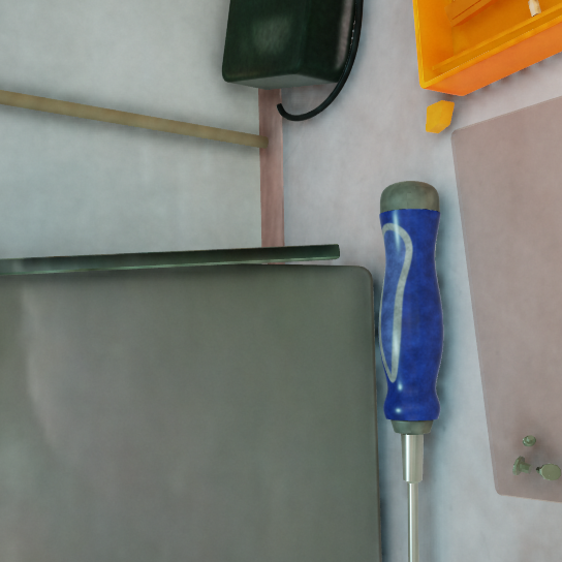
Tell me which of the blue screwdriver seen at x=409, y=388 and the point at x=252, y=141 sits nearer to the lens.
the blue screwdriver seen at x=409, y=388

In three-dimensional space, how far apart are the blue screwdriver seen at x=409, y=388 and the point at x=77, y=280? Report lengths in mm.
133 mm

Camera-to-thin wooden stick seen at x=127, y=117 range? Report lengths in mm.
374 mm

